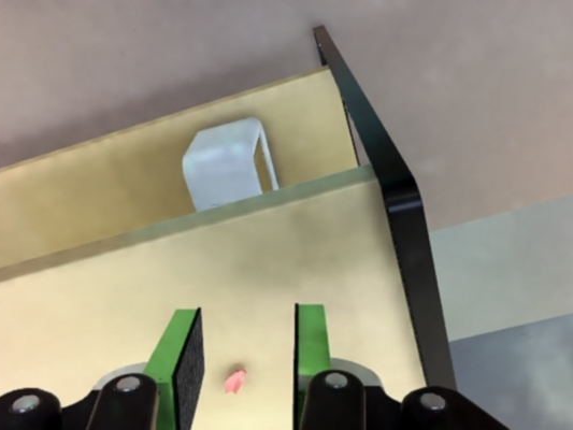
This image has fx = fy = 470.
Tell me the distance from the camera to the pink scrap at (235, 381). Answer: 20.9 centimeters
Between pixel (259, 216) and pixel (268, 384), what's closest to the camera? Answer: Pixel (259, 216)
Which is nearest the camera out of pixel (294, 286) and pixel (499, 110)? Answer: Pixel (294, 286)
